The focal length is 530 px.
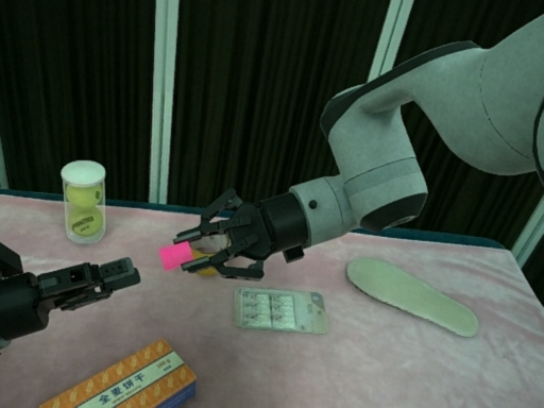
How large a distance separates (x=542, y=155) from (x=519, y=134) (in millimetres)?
116

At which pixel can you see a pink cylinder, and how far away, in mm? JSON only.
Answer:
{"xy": [175, 256], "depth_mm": 688}

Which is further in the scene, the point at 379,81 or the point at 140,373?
the point at 140,373

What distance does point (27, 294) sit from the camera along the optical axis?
0.625 metres

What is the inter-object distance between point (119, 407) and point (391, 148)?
511 mm

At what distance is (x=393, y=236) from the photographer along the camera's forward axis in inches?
48.15

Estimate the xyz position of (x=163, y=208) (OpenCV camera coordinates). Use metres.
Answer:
(-0.241, 0.011, 1.167)

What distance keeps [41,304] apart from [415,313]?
682mm

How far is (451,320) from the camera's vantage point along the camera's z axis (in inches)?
40.42

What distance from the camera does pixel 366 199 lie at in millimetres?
634

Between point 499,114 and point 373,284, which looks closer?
point 499,114

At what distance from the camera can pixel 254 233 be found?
71.2cm

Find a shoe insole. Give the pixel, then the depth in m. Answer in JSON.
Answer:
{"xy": [380, 285], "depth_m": 1.067}

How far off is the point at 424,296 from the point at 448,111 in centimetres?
68.4

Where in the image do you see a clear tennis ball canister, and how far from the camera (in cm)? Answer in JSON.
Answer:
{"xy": [91, 203], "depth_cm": 99.5}

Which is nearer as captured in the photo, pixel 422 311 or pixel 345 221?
pixel 345 221

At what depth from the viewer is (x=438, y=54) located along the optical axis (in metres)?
0.485

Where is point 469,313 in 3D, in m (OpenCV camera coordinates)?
(0.393, 0.219, 1.050)

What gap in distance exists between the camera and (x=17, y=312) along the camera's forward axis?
0.620 meters

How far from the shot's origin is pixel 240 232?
71.1 centimetres
